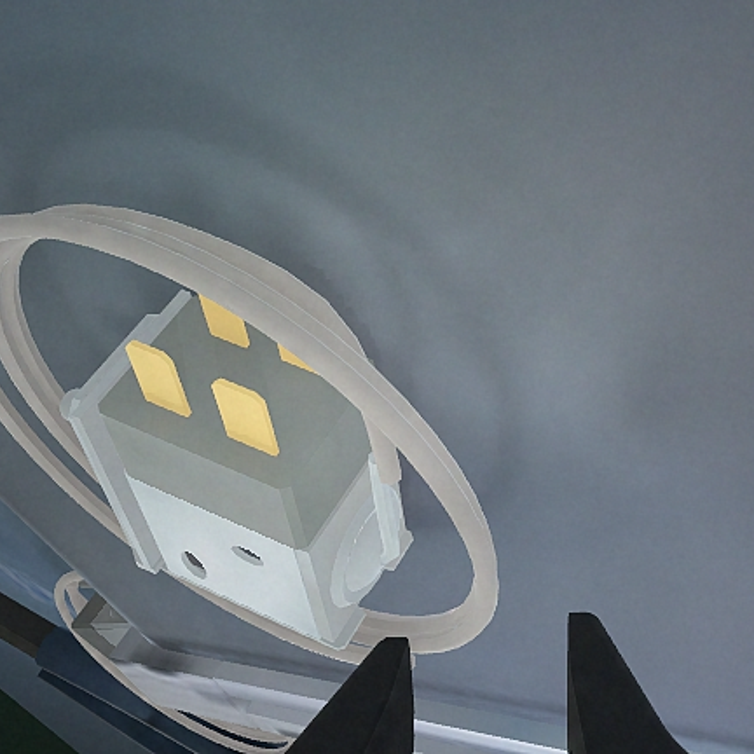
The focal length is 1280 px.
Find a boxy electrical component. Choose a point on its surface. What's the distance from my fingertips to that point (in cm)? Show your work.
Where the fingertips would meet: pixel (489, 666), depth ≈ 14.9 cm
Boxy electrical component: pixel (266, 451), depth ≈ 15.7 cm
Forward = object depth - fingertip depth = 15.7 - 14.9 = 0.8 cm
Right of the fingertips ≈ -2.8 cm
Down from the fingertips ≈ -2.5 cm
Straight-line distance = sqrt(forward^2 + right^2 + down^2) = sqrt(0.8^2 + (-2.8)^2 + (-2.5)^2) = 3.8 cm
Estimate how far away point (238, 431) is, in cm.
15.6
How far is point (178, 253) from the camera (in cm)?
14.0
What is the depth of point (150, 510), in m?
0.177
